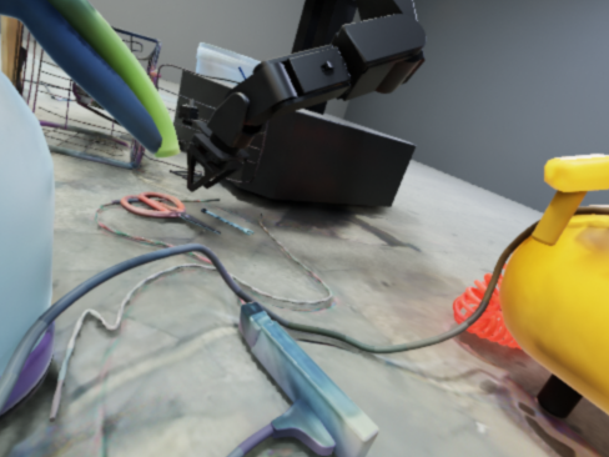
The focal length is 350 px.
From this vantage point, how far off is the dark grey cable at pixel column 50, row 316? Around 9.7 inches
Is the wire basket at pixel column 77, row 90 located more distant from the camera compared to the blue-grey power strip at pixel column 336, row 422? Yes
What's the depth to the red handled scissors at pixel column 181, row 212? Around 25.2 inches
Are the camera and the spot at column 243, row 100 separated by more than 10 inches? Yes
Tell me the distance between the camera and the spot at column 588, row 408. Around 19.1 inches
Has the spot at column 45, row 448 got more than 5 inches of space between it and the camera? Yes
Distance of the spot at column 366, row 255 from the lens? Around 30.0 inches
